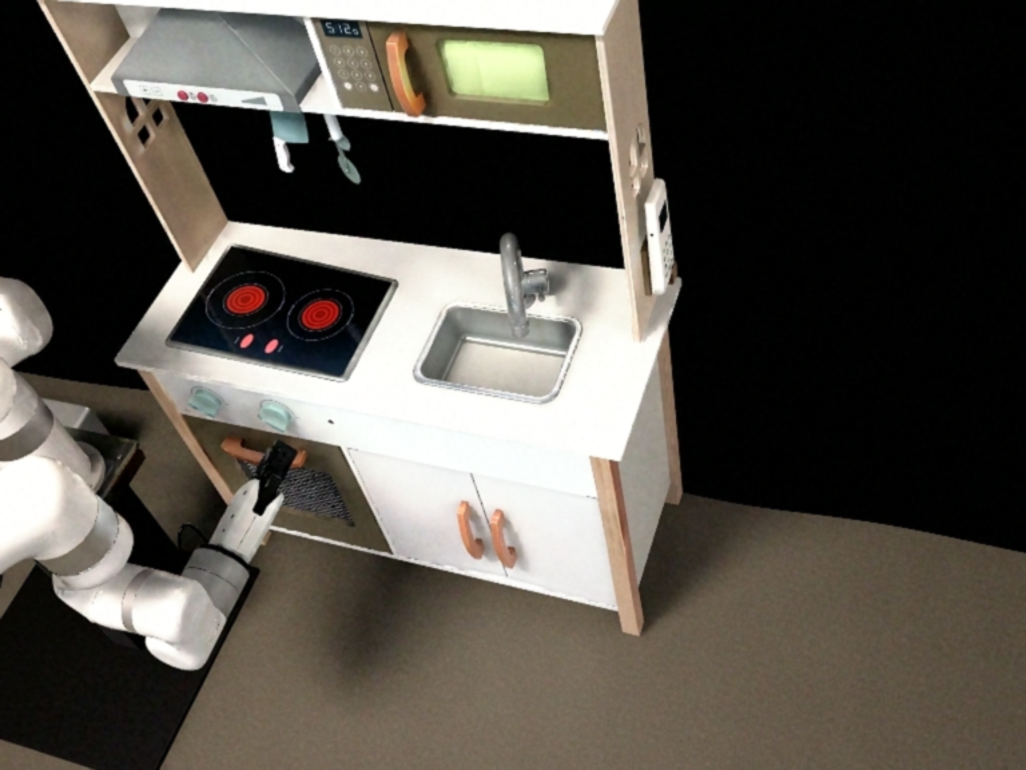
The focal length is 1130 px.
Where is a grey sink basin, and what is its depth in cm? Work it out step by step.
Location: (476, 345)
Opposite edges: (427, 338), (570, 363)
Apparent span = sqrt((570 - 427)^2 + (363 - 338)^2) = 145 px
Real span: about 19.2 cm
Distance from the camera = focal length * real span / apparent span = 1130 * 19.2 / 145 = 149.6 cm
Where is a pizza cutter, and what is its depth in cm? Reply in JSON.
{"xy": [346, 165], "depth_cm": 141.1}
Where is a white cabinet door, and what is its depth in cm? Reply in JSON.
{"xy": [519, 519], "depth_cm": 152.7}
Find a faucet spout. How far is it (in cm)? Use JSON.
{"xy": [512, 285], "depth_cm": 130.5}
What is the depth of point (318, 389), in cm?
142.7
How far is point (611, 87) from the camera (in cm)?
109.7
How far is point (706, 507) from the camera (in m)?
1.795
